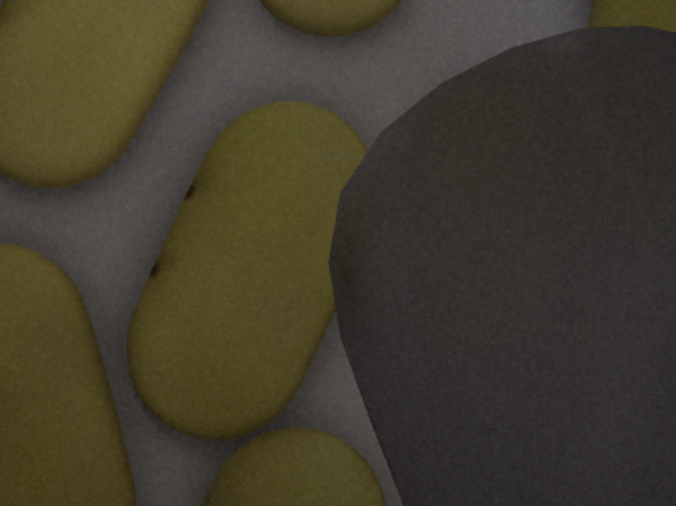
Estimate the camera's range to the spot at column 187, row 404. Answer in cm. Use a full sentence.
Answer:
The photo places the spot at column 187, row 404 at a depth of 27.3 cm.
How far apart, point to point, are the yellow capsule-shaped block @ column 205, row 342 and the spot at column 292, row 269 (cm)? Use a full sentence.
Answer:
The direct distance between the yellow capsule-shaped block @ column 205, row 342 and the spot at column 292, row 269 works out to 2.5 cm.
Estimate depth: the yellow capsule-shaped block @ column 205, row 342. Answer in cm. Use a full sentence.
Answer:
In this image, the depth of the yellow capsule-shaped block @ column 205, row 342 is roughly 27.4 cm.
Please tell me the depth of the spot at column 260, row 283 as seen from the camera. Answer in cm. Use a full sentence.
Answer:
The camera's distance to the spot at column 260, row 283 comes out to 27.6 cm.
